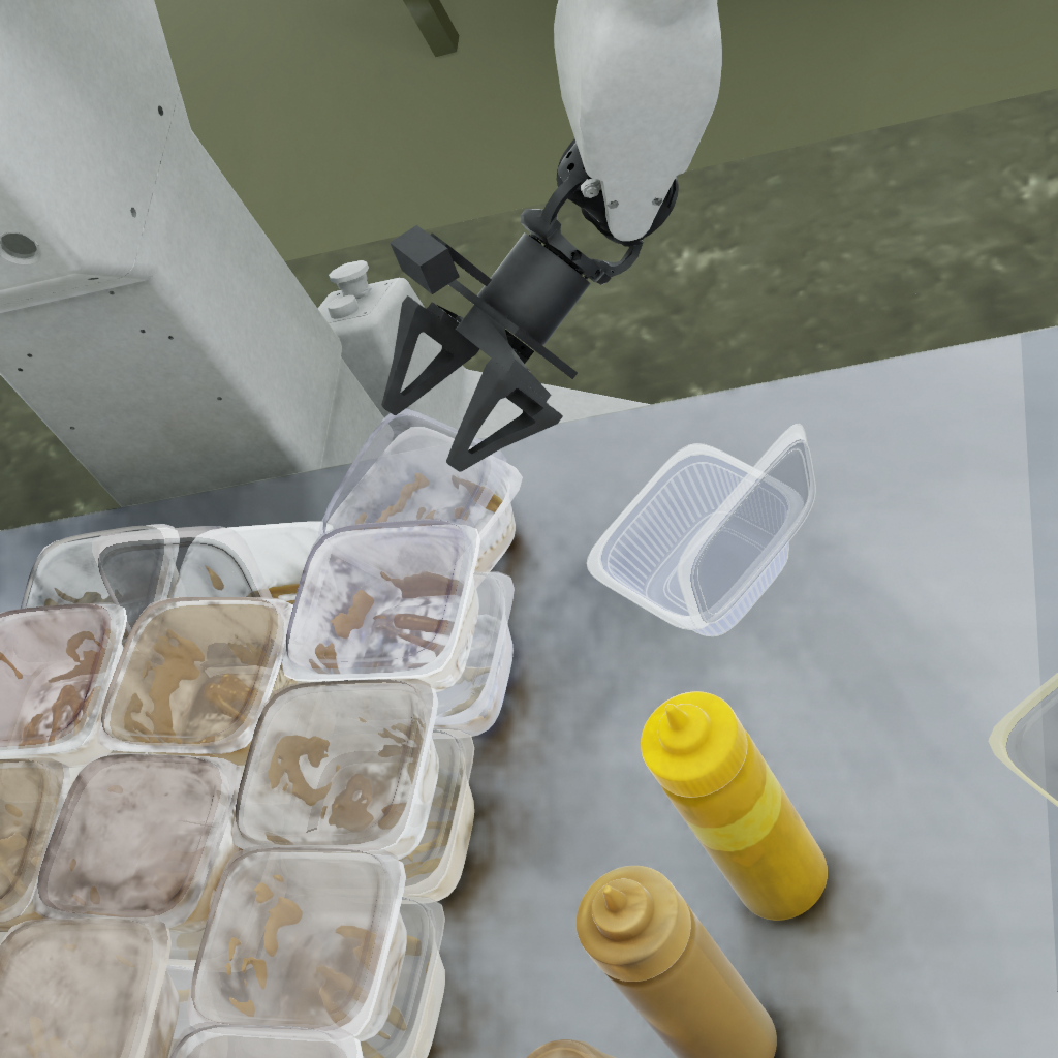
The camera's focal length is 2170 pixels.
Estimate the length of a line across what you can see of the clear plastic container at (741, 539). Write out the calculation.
Actual size ≈ 10.9 cm
Edge pixels: (660, 468), (780, 572)
Size in pixels = √((780 − 660)² + (572 − 468)²) = 159 px
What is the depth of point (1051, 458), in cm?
141.7
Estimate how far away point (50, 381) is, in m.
1.70
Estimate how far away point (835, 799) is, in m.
1.33
